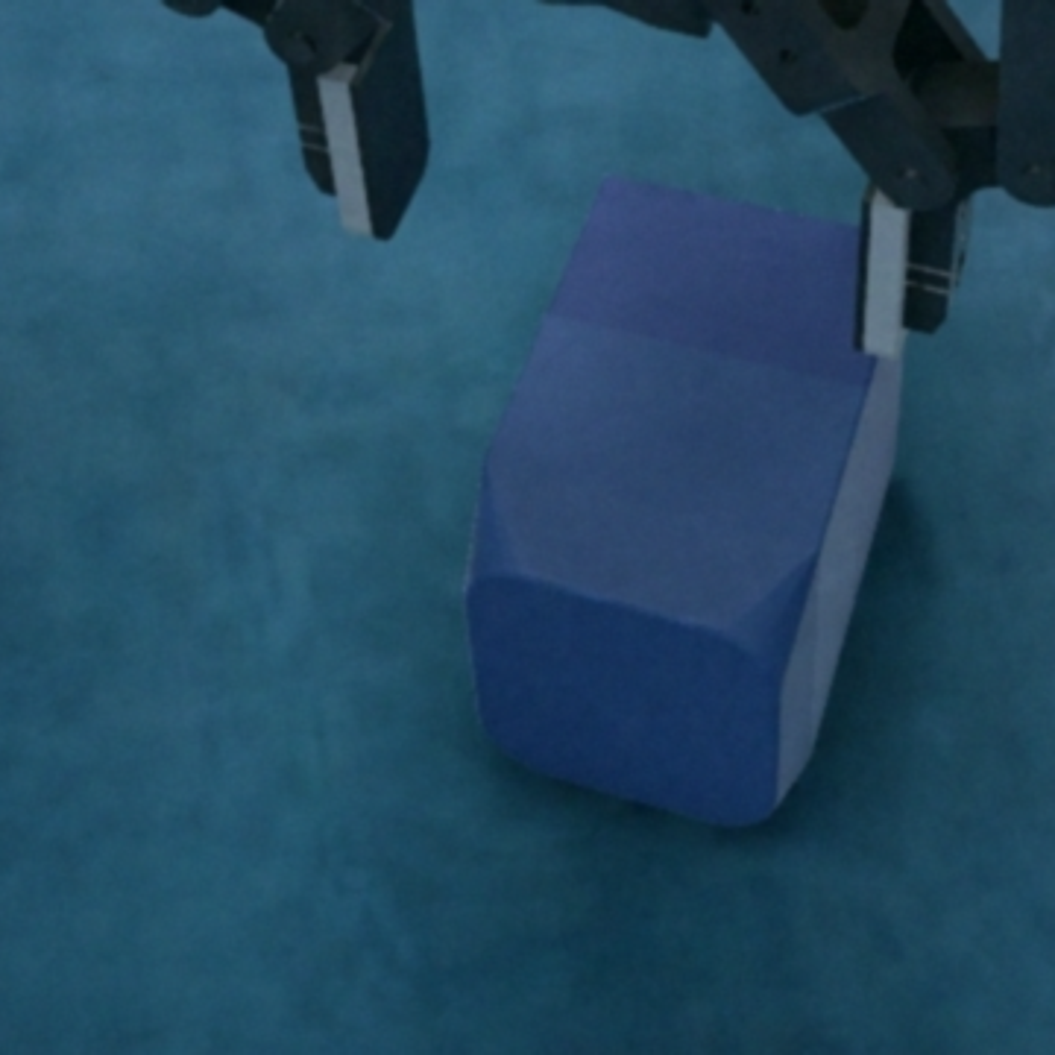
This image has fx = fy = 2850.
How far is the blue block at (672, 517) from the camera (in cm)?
52.3
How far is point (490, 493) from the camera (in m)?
0.48
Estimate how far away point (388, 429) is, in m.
0.58
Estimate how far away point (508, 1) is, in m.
0.65
